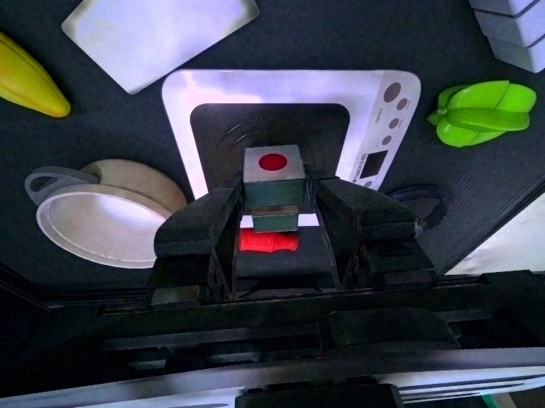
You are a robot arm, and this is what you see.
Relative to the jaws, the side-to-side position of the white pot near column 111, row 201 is 176 mm left.
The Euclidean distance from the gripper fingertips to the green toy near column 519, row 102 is 186 mm.
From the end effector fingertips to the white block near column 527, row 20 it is 162 mm.
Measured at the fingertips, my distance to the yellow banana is 167 mm.
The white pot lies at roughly 253 mm from the camera.
